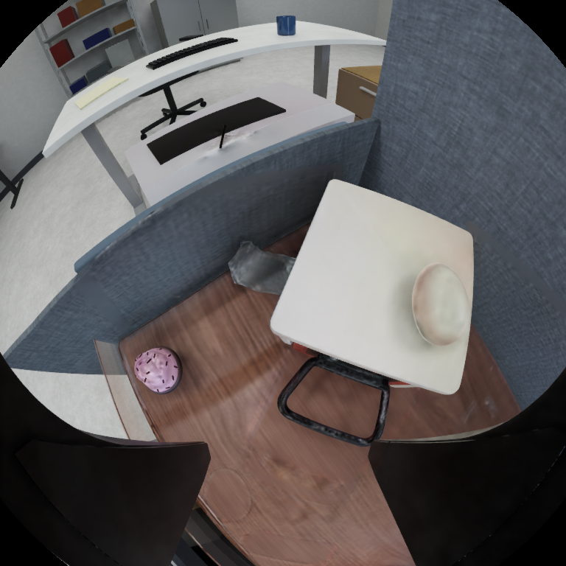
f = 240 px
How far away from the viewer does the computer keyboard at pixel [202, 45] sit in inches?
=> 23.4 in
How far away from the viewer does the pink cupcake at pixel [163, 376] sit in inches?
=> 7.7 in
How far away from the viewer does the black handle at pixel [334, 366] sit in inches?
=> 7.6 in
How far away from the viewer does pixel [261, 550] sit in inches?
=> 6.0 in
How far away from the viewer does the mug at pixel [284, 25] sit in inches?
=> 23.5 in
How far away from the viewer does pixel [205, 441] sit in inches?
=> 8.2 in
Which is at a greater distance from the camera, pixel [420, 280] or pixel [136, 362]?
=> pixel [136, 362]
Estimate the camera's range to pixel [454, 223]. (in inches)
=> 8.6 in
